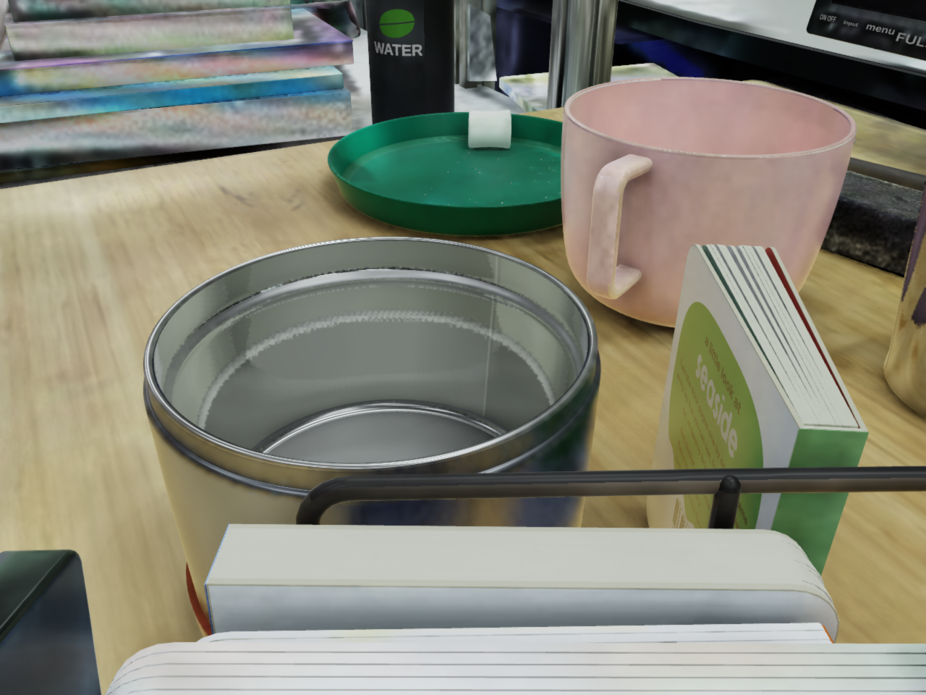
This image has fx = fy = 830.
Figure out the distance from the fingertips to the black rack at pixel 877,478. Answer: Around 0.065 metres
